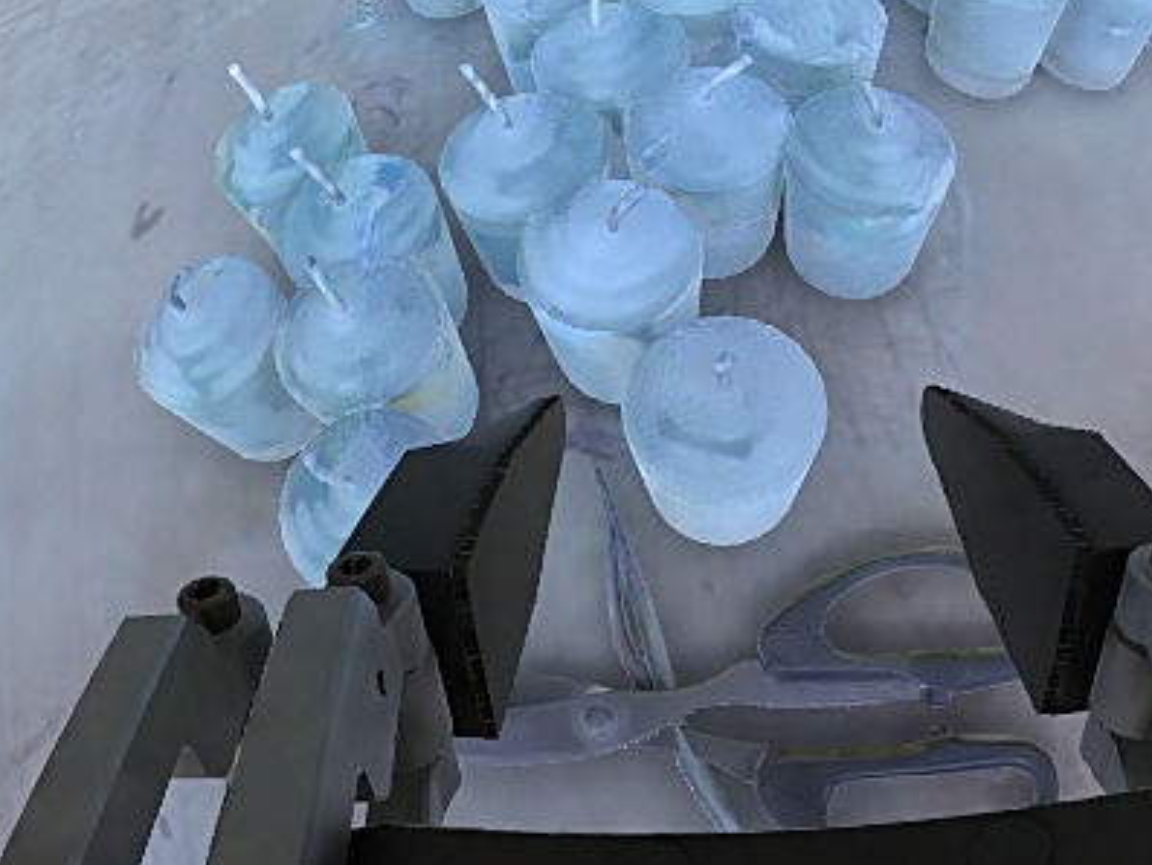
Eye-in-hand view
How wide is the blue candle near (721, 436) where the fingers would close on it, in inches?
1.5
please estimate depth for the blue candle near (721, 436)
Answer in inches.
6.1
